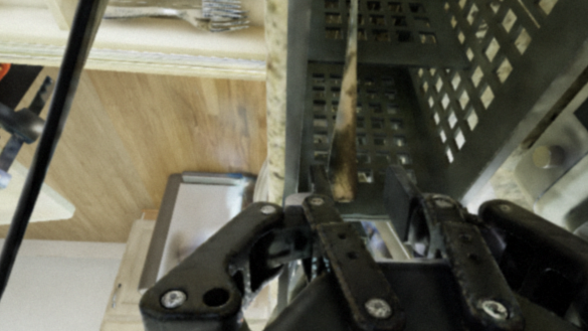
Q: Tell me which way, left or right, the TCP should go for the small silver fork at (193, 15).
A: Left.
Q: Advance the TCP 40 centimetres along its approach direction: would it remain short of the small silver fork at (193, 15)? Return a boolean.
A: False
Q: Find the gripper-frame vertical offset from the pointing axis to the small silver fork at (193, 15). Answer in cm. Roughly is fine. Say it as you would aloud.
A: Up by seven centimetres.
